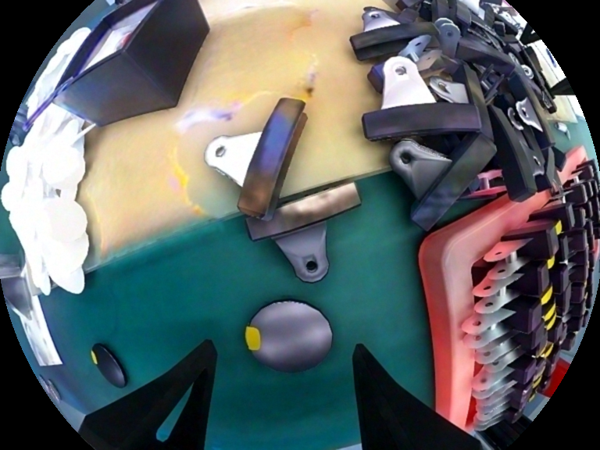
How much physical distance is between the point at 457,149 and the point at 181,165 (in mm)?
151

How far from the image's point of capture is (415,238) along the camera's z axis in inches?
4.69

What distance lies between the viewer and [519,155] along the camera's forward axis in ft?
0.210

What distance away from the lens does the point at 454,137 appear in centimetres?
8.9

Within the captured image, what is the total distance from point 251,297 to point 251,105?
115mm

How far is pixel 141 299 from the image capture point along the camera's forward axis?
0.118 m

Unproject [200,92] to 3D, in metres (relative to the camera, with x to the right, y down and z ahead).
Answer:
(-0.066, -0.088, 0.110)

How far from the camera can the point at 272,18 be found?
0.371 feet

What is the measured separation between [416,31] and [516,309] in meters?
0.169

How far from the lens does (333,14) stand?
4.46 inches

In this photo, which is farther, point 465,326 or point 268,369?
point 268,369

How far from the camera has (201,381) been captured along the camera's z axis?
0.074 metres

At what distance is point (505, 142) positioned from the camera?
0.070 meters

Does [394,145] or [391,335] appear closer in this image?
[394,145]

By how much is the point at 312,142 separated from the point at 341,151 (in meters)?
0.017

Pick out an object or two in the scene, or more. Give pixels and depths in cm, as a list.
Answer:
- black open box [152,88]: 8.2 cm

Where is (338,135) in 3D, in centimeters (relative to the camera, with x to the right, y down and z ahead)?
(2.1, -5.0, 10.8)
